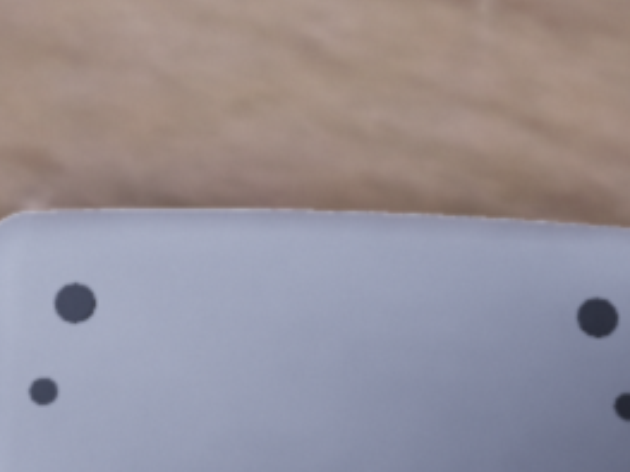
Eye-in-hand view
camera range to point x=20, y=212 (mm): 138
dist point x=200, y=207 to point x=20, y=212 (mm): 15
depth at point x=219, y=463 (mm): 123
